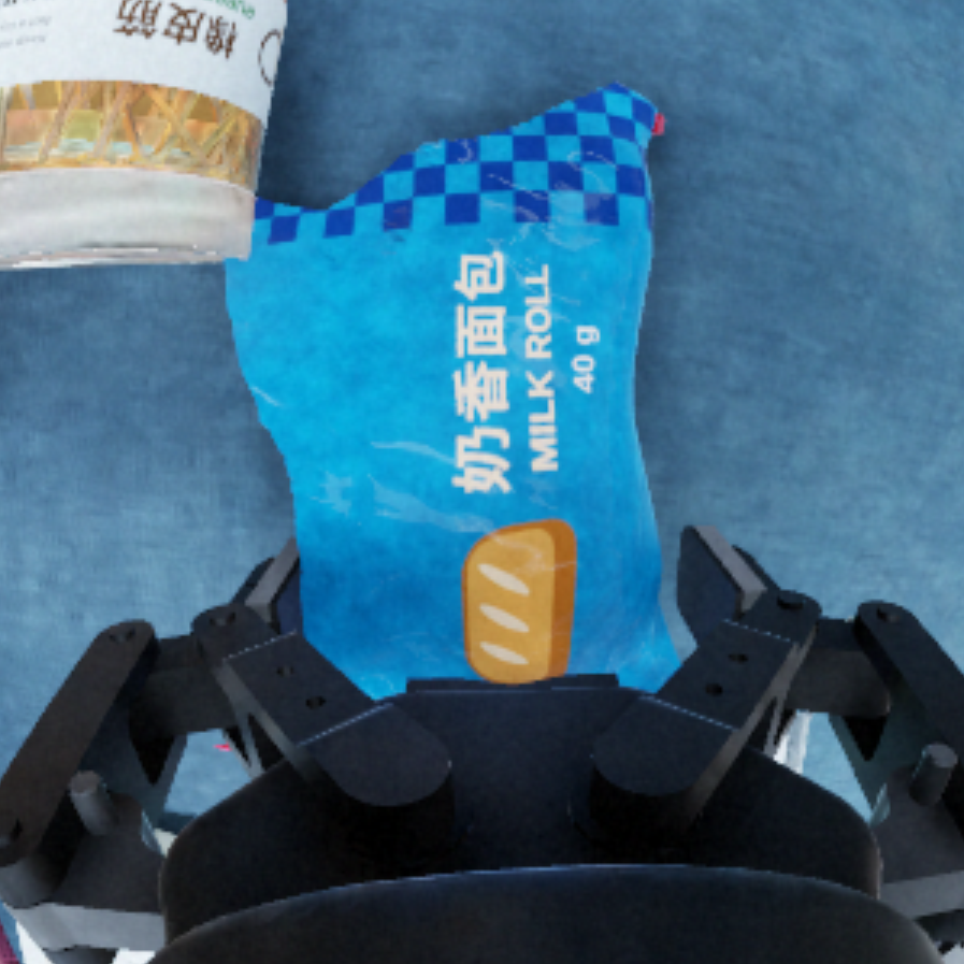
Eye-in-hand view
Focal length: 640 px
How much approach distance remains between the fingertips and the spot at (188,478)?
2.7 cm.
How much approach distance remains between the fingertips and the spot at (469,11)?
3.0 cm.
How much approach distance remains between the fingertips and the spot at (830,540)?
3.0 cm.
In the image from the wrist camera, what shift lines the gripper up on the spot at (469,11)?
Left by 0.8 cm; up by 14.3 cm.
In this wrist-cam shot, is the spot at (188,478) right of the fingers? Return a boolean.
False
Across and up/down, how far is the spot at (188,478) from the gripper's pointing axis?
Left by 9.2 cm; up by 1.5 cm.
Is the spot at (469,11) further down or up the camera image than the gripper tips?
Up.
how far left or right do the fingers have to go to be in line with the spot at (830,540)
Right by 10.7 cm.
